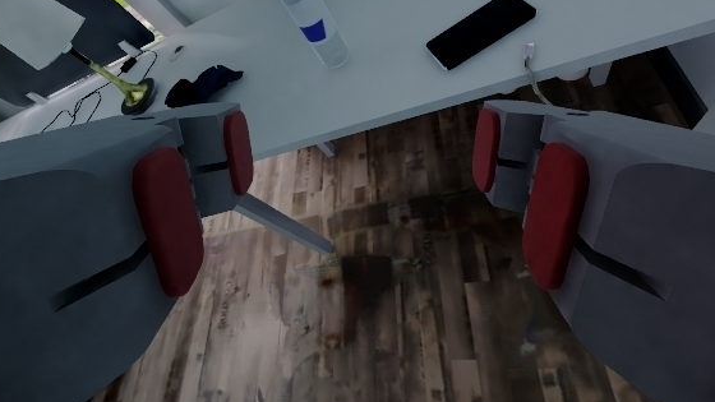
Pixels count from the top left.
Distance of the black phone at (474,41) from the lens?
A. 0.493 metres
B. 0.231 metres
A.

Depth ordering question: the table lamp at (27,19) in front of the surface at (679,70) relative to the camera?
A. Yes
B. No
A.

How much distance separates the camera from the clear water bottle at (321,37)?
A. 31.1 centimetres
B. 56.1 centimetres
B.

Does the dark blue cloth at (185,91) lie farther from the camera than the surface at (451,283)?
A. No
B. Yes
A.

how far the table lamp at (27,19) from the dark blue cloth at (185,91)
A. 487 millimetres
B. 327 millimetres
B.

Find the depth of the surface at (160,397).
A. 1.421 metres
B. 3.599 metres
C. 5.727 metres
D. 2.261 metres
A.

